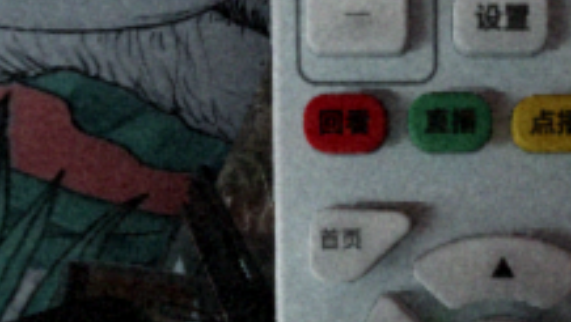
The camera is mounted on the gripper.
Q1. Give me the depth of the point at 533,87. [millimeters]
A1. 54 mm.

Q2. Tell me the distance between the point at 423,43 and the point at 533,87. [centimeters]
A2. 1.2 cm.

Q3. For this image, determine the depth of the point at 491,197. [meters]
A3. 0.054 m.

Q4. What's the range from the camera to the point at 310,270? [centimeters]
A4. 5.8 cm.

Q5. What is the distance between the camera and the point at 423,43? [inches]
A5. 2.2 in.

